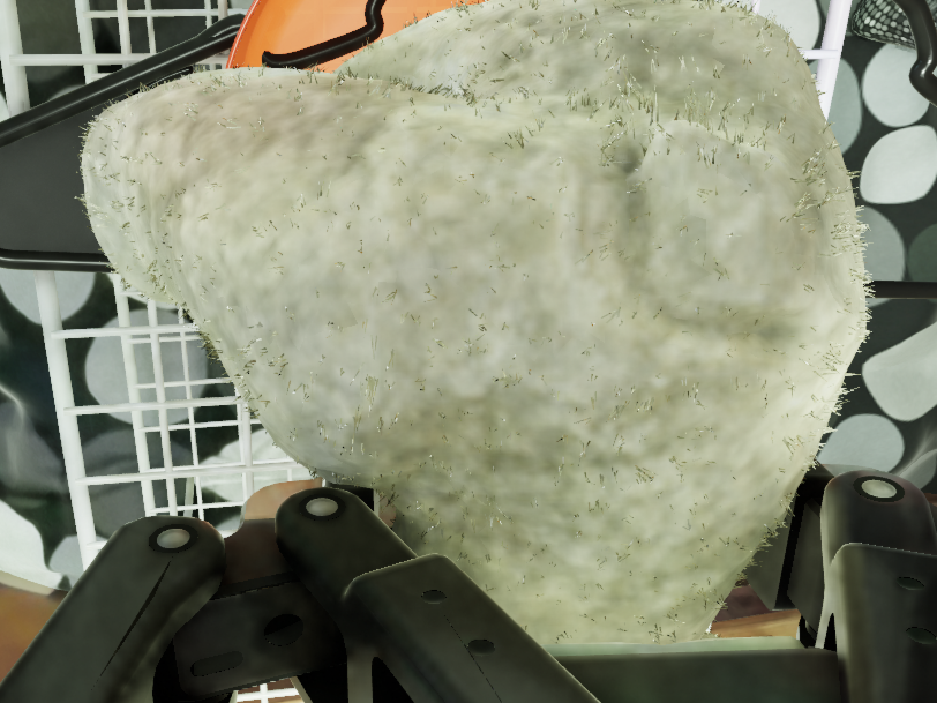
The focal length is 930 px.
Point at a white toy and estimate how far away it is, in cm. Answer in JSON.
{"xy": [388, 244], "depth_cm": 10.2}
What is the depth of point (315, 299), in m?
0.105
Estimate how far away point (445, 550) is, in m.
0.128
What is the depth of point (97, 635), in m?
0.095
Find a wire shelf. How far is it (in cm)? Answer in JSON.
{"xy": [65, 386], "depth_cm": 29.7}
